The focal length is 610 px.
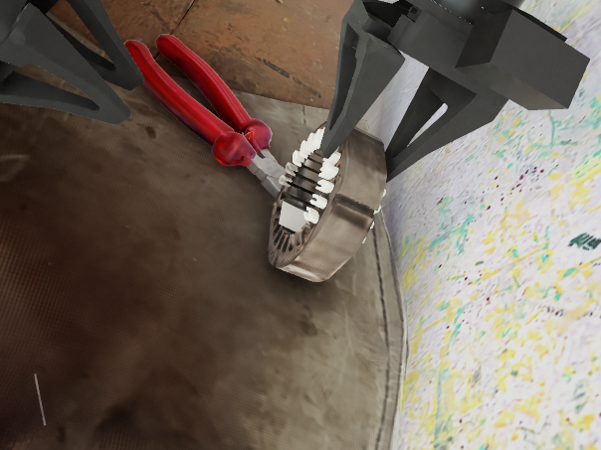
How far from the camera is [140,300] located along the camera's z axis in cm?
33.9

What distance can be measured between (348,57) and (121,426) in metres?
0.232

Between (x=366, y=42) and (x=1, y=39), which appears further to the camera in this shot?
(x=366, y=42)

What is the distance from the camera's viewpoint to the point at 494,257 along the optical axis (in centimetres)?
38.3

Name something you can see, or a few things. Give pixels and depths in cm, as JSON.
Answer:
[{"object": "red pliers", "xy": [241, 136], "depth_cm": 43.9}, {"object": "toothed metallic ring", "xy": [353, 190], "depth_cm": 34.5}]

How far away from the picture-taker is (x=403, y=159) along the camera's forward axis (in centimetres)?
36.1

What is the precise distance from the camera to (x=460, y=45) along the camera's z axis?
0.311 meters

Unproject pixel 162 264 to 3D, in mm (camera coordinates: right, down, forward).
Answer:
(-82, 24, 361)

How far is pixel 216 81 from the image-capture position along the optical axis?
46.7 centimetres

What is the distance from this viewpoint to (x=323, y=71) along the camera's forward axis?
610mm

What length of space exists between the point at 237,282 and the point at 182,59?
19.4 centimetres

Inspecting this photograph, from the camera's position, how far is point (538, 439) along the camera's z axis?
0.274 metres

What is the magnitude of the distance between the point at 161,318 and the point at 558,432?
20.4 cm

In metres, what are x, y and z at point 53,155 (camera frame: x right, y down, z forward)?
(-0.150, -0.042, 0.368)

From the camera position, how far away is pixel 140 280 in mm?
346

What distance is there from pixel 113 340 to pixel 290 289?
127 mm

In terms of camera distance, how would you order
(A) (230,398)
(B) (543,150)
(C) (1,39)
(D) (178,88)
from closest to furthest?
(C) (1,39) → (A) (230,398) → (B) (543,150) → (D) (178,88)

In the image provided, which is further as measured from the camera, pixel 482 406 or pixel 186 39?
pixel 186 39
